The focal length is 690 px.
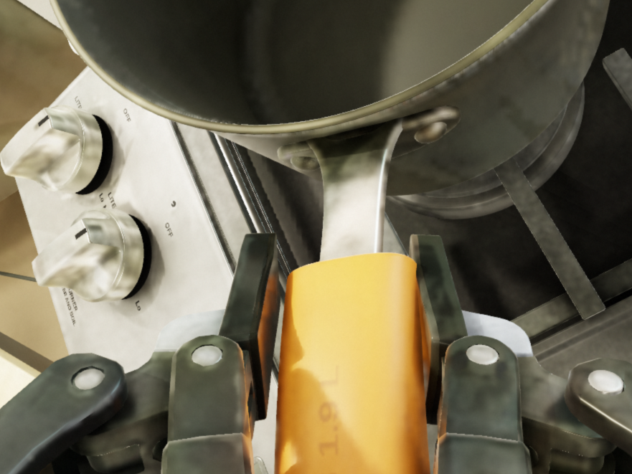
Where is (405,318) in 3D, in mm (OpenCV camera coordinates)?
(17, 15, 127)

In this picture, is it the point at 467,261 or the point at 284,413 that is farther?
the point at 467,261

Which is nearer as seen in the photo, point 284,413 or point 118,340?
point 284,413

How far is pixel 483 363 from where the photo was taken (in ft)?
0.369

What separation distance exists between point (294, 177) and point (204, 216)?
5.6 cm

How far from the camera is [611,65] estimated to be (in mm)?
280

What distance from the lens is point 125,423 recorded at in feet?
0.360

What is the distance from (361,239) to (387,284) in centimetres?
1.9

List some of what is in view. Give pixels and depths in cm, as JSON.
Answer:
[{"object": "cast iron grate", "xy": [565, 307], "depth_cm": 29.4}, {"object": "range knob", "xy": [37, 148], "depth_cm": 38.2}]

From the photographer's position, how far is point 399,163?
0.676 feet

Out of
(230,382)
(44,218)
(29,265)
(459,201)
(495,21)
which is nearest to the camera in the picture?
(230,382)

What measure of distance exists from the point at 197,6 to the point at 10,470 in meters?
0.213

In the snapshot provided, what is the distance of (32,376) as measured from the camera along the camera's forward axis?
64.0 centimetres

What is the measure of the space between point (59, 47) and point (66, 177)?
33.81 inches

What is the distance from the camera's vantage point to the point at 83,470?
116 mm

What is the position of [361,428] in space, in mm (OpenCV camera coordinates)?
(8, 32, 115)

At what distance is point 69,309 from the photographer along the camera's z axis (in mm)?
419

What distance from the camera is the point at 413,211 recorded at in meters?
0.353
